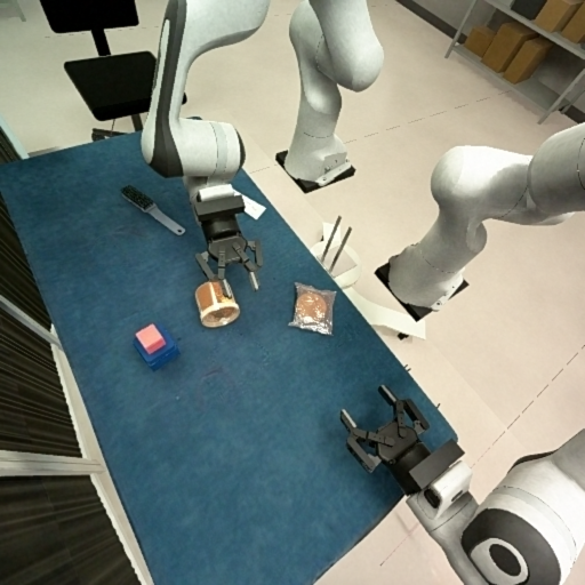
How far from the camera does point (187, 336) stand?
69.5cm

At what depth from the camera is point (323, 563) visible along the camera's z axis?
539mm

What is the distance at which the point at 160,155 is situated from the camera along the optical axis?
523mm

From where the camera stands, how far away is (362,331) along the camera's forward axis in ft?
2.526

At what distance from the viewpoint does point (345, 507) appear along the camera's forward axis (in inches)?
22.99

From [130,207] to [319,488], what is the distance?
80.5cm

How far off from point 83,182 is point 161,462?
0.748 metres

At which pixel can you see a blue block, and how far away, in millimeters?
(163, 355), 628 millimeters

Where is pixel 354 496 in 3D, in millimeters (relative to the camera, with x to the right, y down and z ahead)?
(117, 384, 595)

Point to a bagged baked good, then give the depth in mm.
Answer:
[309,304], 751 mm

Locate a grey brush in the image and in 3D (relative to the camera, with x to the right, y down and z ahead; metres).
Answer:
[137,197], at (-0.407, -0.251, 0.832)

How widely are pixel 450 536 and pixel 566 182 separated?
49.0cm

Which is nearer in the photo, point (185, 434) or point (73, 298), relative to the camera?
point (185, 434)

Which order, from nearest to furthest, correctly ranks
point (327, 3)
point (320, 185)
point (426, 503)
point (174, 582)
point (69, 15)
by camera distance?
point (426, 503)
point (174, 582)
point (327, 3)
point (320, 185)
point (69, 15)

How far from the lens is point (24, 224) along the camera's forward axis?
2.517 ft

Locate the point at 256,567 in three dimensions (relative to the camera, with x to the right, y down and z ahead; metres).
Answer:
(-0.059, 0.454, 0.523)

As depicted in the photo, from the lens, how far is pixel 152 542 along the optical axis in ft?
1.697

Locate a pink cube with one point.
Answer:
(149,343)

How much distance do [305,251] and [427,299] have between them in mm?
336

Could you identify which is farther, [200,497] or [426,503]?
[200,497]

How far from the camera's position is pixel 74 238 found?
77.1 cm
